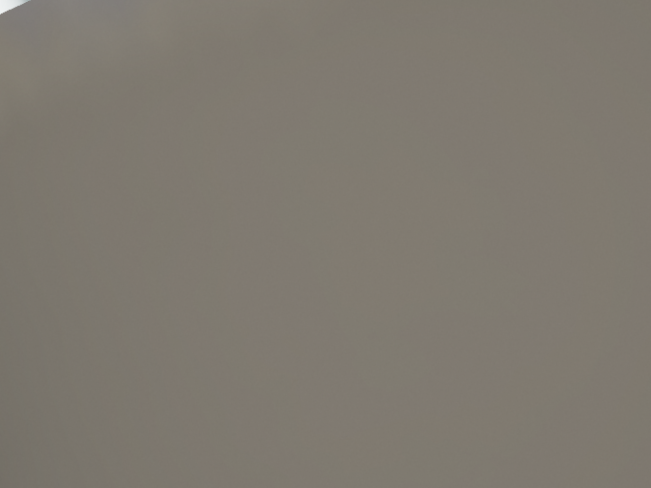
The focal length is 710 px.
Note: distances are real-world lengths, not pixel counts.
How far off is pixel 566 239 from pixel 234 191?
3.679 ft

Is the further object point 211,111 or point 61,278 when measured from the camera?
point 61,278

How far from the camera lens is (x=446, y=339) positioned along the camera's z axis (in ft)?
7.88

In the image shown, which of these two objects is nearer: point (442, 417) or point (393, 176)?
point (393, 176)

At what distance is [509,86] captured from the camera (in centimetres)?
213.5

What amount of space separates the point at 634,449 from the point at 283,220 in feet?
4.54

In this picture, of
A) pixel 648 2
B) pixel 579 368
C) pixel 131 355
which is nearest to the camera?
pixel 648 2

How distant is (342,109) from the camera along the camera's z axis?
2.31 meters

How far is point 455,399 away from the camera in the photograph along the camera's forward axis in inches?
96.25

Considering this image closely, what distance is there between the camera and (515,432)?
94.74 inches

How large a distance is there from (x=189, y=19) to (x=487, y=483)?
1.90 meters

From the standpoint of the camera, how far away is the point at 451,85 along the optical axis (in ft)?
7.17

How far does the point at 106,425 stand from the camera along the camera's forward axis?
296.8 centimetres

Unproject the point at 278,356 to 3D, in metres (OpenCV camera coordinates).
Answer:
(-0.174, 0.415, 2.623)

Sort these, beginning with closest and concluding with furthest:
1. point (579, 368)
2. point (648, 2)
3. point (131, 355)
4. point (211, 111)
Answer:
point (648, 2) → point (579, 368) → point (211, 111) → point (131, 355)

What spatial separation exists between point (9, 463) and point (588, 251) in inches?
104.05

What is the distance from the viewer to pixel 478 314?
234.3 cm

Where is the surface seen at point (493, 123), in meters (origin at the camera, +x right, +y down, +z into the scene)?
(0.512, -0.366, 2.177)

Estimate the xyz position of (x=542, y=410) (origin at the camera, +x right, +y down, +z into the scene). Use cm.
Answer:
(72.1, 55.3, 235.7)

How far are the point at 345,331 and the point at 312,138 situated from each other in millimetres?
683

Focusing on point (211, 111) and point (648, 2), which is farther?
point (211, 111)

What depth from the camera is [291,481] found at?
9.010 ft

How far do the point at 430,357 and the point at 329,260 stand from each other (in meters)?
0.48
